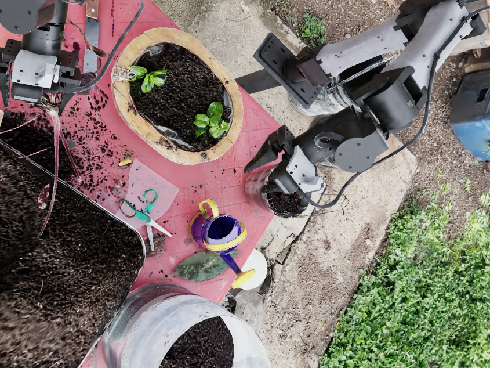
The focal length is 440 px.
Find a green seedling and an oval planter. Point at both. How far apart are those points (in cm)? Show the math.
Green seedling: at (202, 123), depth ≈ 93.4 cm
Oval planter: at (166, 112), depth ≈ 92.3 cm
Difference across the image ≈ 7.9 cm
Depth difference = 93.4 − 92.3 = 1.1 cm
Distance = √(difference across the image² + depth difference²) = √(7.9² + 1.1²) = 8.0 cm
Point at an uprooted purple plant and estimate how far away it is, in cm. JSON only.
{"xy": [48, 107], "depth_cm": 71.1}
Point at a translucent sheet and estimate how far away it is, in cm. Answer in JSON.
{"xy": [170, 191], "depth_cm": 102.3}
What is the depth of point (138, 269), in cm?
90.2
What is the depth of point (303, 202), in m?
1.051
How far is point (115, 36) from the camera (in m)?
0.967
